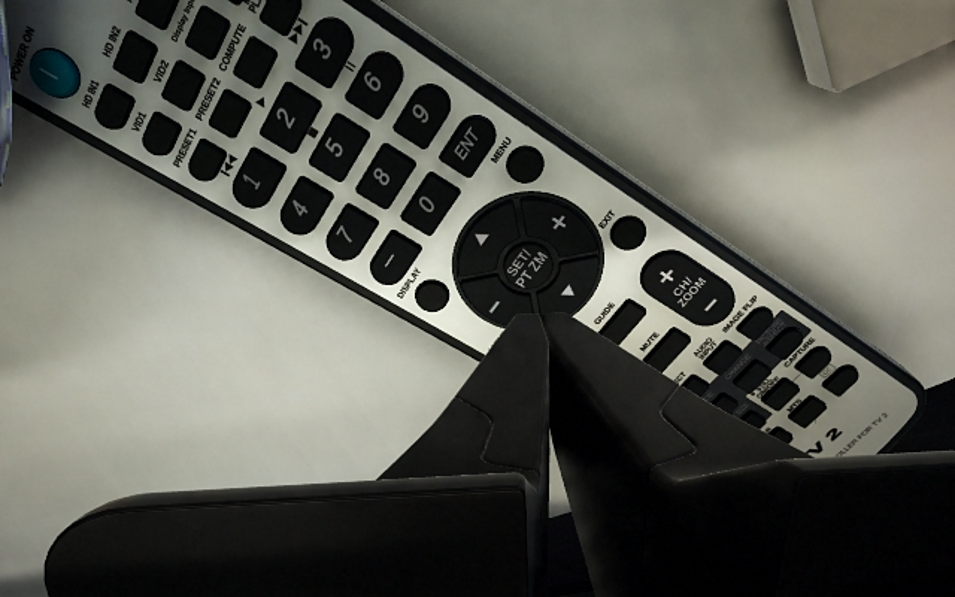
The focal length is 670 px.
fingers to pixel (x=81, y=358) forward along the gripper's axis - 4.7 cm
gripper approach offset of pixel (x=946, y=266) - 4.8 cm
end effector tip to pixel (x=79, y=297) distance - 11.6 cm
gripper lateral delta to pixel (x=81, y=358) - 10.9 cm to the left
required lateral move for pixel (x=946, y=266) - Right
